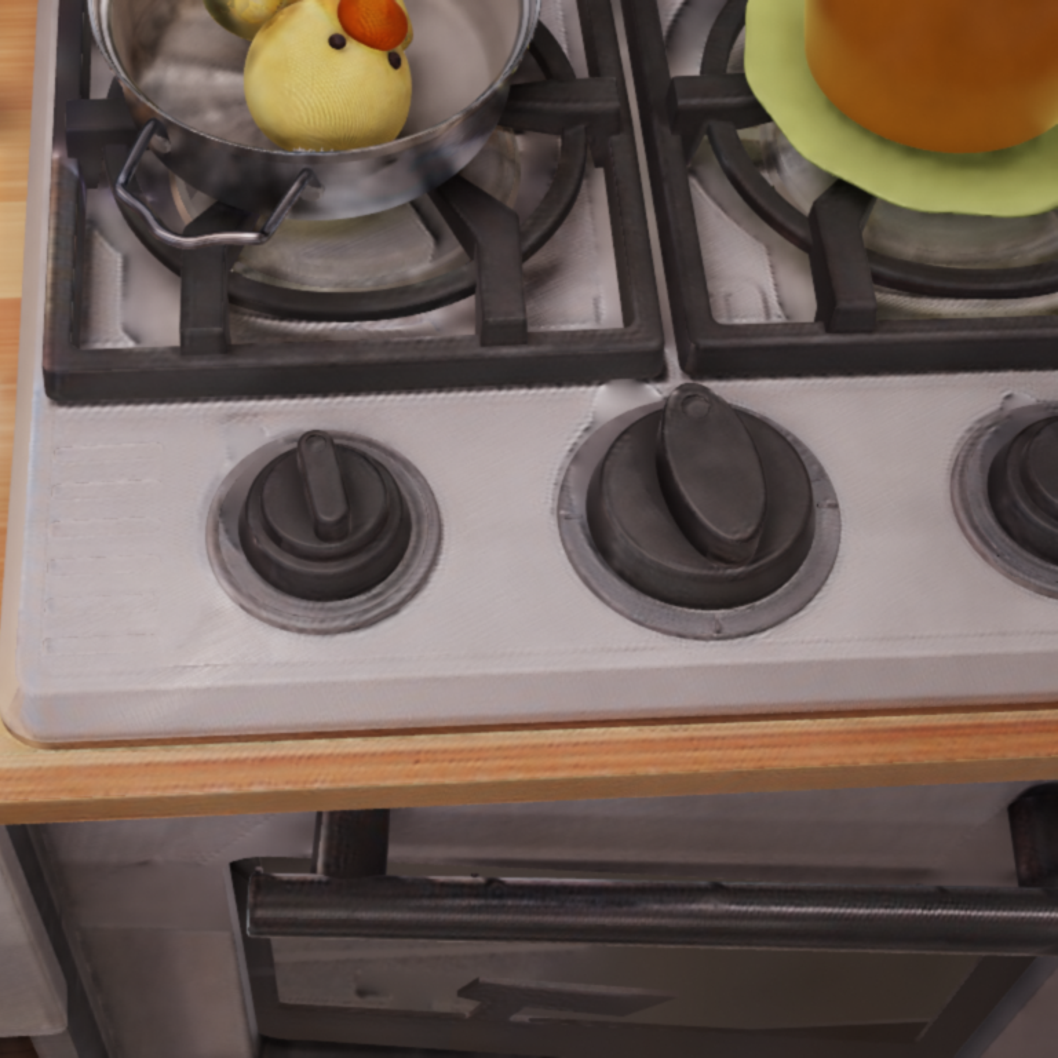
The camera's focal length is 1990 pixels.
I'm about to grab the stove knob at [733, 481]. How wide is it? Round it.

0.05 m

